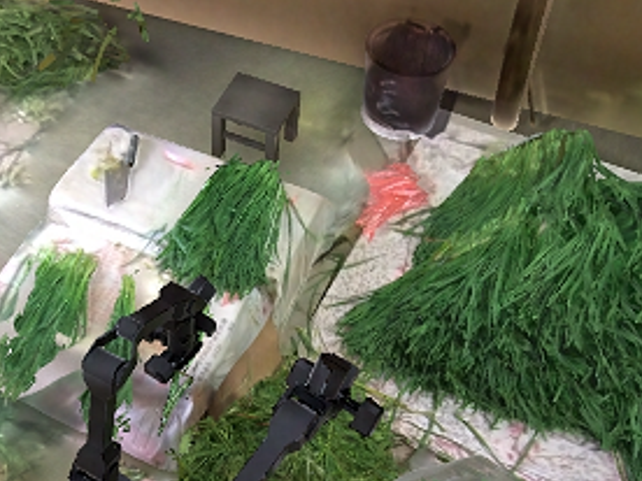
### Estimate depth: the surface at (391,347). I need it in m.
Roughly 2.55 m.

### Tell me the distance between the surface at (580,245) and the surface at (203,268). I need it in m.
Roughly 0.95 m.

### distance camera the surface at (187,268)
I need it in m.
Roughly 2.35 m.

